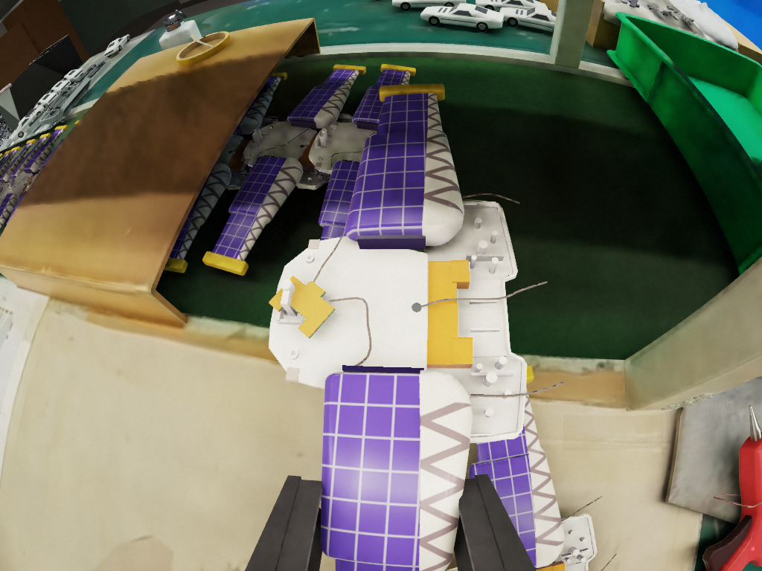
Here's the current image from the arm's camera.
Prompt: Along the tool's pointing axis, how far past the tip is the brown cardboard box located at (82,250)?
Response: 15.6 cm.

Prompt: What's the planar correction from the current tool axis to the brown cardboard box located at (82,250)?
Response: Left 27.1 cm and up 7.7 cm.

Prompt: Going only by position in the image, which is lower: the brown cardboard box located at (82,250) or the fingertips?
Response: The fingertips.

